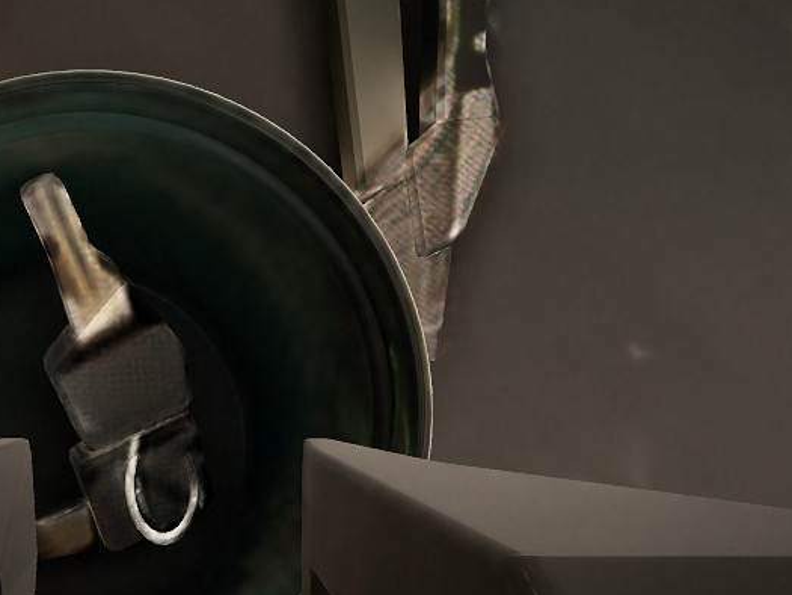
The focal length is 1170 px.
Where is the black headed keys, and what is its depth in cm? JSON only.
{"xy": [101, 348], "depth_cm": 16.7}
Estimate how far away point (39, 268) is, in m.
0.196
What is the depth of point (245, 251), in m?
0.168
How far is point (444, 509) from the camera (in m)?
0.047
